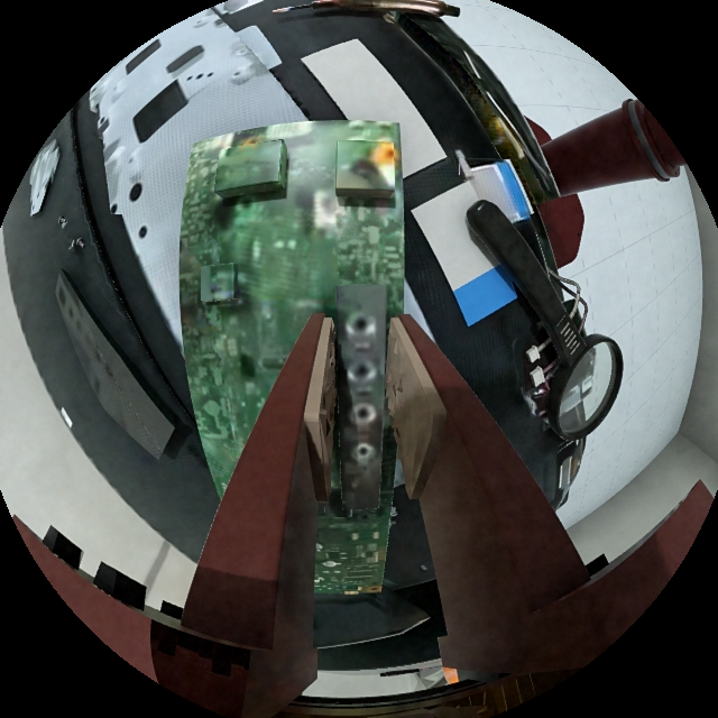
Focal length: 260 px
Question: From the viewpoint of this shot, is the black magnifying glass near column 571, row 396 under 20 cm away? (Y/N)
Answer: Y

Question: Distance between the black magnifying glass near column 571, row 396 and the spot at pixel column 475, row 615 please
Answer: Just about 16.4 cm.

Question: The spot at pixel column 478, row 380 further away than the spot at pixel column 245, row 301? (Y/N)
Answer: Y

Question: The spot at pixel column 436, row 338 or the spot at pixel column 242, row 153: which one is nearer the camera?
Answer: The spot at pixel column 242, row 153 is closest.

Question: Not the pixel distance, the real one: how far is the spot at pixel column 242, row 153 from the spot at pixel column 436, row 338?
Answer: They're about 11.2 cm apart.

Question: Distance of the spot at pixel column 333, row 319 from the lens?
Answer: Roughly 8.1 cm.

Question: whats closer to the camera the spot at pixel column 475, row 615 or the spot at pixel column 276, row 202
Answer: Closer: the spot at pixel column 475, row 615

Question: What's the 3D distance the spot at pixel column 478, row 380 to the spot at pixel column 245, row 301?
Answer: Somewhere around 11.7 cm.

